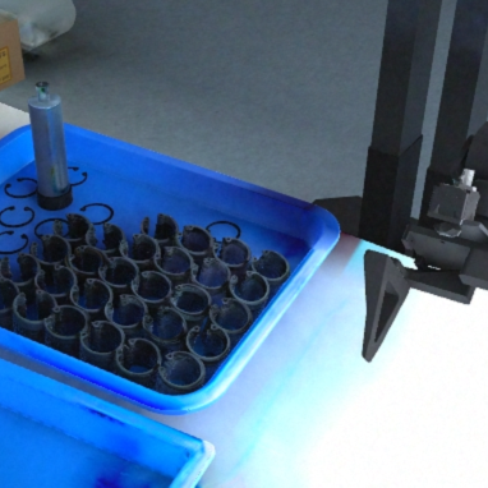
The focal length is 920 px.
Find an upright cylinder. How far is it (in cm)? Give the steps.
Pixel: (51, 151)
Edge pixels: (31, 141), (64, 137)
Size in the image = √((64 − 31)² + (141 − 137)²) = 33 px
Actual size ≈ 3.2 cm
Depth = focal length × actual size / size in the image = 920 × 3.2 / 33 = 89.2 cm
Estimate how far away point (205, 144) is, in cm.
243.8
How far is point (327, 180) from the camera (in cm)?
233.3
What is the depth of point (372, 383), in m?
0.78
